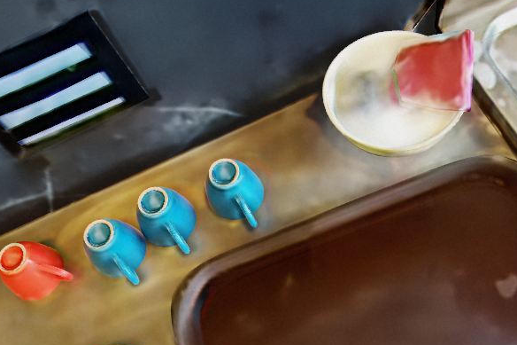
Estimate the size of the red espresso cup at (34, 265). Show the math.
Real size ~ 6.6 cm
Opposite edges: (5, 284), (57, 251)
Size in the image = sqrt((57 - 5)**2 + (284 - 251)**2) = 62 px
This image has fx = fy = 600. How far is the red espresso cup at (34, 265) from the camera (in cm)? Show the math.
Distance from the camera = focal length * real size / size in the image = 600 * 6.6 / 62 = 63.9 cm
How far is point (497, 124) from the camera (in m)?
0.670
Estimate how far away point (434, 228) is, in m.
0.628
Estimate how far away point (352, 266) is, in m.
0.627
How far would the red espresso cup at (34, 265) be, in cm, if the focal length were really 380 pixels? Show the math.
Distance from the camera = focal length * real size / size in the image = 380 * 6.6 / 62 = 40.5 cm
